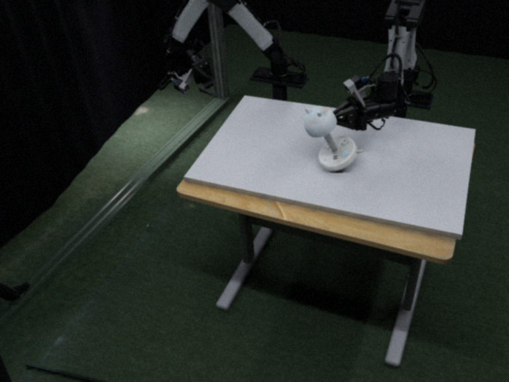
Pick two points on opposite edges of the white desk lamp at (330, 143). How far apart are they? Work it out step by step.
True size: about 20.3 cm
Edge pixels: (306, 112), (348, 165)
Size in pixels = sqrt((348 - 306)^2 + (165 - 112)^2) = 68 px
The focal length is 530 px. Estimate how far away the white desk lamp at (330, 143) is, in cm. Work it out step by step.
Depth = focal length * true size / size in pixels = 530 * 20.3 / 68 = 158.2 cm
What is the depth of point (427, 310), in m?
1.89
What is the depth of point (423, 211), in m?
1.43
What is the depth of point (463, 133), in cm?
169.0
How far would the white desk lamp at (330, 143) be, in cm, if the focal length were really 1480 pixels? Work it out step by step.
Depth = focal length * true size / size in pixels = 1480 * 20.3 / 68 = 441.8 cm
